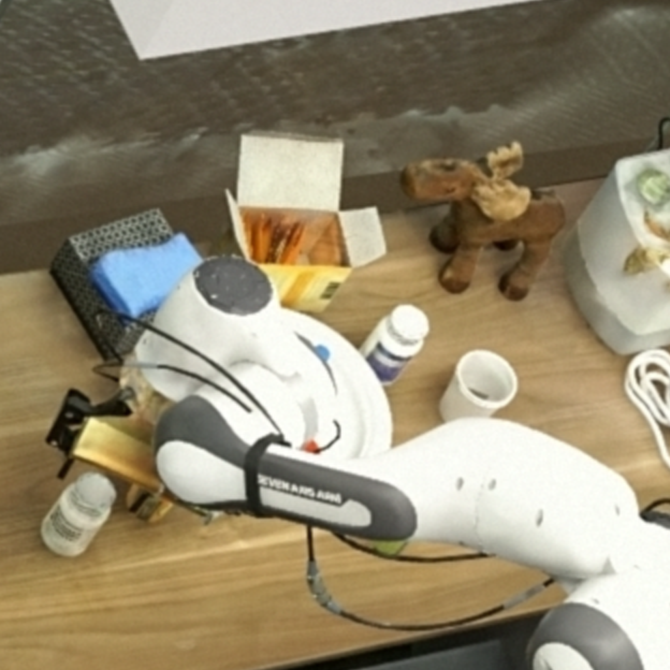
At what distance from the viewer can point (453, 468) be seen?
4091 mm

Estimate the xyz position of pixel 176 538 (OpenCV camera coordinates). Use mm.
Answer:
(-148, 190, 4602)

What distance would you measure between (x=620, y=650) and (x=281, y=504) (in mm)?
333

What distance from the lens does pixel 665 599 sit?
13.280 ft

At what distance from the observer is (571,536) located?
4.040m

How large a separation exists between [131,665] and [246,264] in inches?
18.28

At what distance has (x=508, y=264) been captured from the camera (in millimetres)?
4945

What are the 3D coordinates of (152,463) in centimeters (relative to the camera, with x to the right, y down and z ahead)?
(-15.9, 11.2, 430.6)

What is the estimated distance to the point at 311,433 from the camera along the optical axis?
13.933ft

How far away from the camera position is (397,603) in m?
4.664

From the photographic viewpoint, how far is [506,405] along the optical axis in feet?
15.902

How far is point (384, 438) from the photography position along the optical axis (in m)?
4.734

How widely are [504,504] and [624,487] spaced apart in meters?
0.100

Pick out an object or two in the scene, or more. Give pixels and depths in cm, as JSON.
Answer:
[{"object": "brown plush moose", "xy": [517, 219], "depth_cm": 483.3}, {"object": "white bottle", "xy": [57, 530], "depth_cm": 451.6}]

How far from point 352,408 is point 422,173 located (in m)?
0.237
